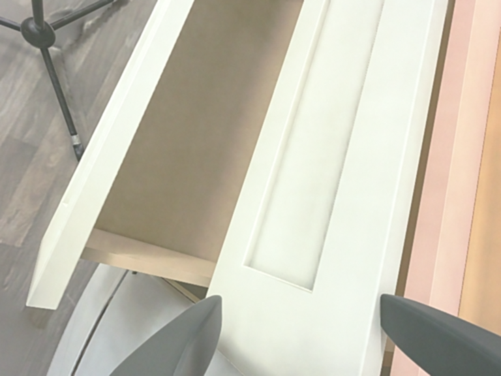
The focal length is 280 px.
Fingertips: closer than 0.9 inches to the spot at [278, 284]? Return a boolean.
false
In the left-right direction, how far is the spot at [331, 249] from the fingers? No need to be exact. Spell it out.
right: one inch
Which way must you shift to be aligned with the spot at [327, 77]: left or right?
right
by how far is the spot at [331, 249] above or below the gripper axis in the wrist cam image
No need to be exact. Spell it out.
up: one inch
